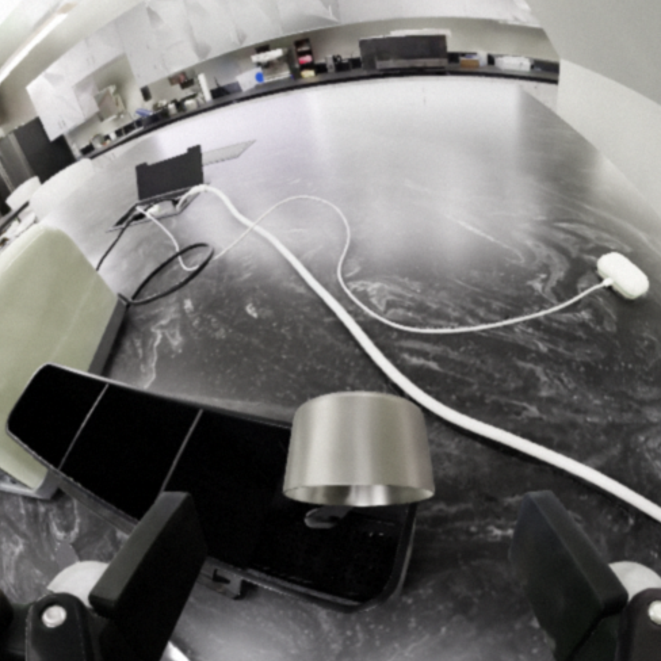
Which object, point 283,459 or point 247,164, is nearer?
point 283,459

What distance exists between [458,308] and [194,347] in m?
0.253

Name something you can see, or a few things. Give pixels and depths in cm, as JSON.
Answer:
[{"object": "black outlet cover lid", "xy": [152, 182], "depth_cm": 69.7}, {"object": "thick white power cord", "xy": [629, 493], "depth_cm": 15.2}, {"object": "black cord", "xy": [138, 302], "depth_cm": 39.0}]

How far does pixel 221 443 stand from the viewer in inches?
6.21

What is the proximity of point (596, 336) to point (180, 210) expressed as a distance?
64.9 cm

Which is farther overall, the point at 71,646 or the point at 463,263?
the point at 463,263

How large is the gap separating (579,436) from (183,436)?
10.26 inches

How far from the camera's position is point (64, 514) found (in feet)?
0.772

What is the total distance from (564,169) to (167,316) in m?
0.635

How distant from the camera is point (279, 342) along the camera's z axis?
1.043ft

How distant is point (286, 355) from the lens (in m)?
0.305

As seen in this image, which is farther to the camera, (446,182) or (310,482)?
(446,182)

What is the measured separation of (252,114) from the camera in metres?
1.143

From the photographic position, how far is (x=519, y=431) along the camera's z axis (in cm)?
21.5

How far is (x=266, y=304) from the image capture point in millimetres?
358

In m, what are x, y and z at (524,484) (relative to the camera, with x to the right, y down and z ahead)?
(0.124, 0.097, 0.190)

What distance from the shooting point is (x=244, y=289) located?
38.3 cm

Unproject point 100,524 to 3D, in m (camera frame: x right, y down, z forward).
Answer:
(-0.196, 0.155, 0.225)
